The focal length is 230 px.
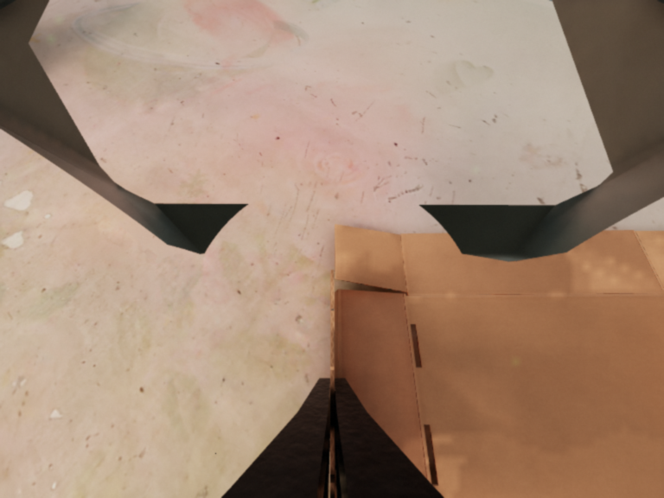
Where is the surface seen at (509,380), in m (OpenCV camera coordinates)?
(0.089, 0.066, 0.118)

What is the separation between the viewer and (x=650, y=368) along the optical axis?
0.118 metres

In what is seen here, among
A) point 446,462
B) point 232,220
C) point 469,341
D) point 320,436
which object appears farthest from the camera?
point 232,220

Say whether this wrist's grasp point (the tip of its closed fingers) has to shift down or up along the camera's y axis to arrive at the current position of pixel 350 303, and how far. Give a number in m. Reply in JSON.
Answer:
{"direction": "up", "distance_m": 0.024}

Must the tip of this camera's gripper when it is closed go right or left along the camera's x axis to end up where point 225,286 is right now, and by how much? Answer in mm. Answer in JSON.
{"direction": "left", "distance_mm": 67}

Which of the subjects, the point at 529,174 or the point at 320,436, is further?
the point at 529,174

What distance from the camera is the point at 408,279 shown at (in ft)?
0.462

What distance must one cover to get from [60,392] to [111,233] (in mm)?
96

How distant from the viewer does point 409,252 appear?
14.7cm

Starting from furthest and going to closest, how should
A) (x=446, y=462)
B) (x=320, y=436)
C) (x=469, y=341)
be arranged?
(x=469, y=341) → (x=446, y=462) → (x=320, y=436)

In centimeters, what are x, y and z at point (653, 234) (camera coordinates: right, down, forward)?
(19.9, -0.9, 14.5)

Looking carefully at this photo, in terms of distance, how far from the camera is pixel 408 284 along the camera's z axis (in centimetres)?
14.0

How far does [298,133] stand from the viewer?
192 mm

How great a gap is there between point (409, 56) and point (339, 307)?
0.245m

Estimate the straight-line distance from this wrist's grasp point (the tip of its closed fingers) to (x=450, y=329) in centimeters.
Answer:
7.8

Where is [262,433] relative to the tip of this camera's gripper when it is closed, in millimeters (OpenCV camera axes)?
(-35, 40, 32)

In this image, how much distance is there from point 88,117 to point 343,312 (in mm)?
282

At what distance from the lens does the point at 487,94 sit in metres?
0.200

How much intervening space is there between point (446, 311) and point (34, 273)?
0.264 meters

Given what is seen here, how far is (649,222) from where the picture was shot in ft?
0.498

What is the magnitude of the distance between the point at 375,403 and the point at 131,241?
0.184 m

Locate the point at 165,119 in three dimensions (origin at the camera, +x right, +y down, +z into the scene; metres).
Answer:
(-0.145, -0.112, 0.203)

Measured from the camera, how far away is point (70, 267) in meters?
0.156

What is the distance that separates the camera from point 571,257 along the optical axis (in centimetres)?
14.2

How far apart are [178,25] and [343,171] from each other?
0.884 feet

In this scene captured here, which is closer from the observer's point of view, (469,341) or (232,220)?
(469,341)

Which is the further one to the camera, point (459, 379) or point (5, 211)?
point (5, 211)
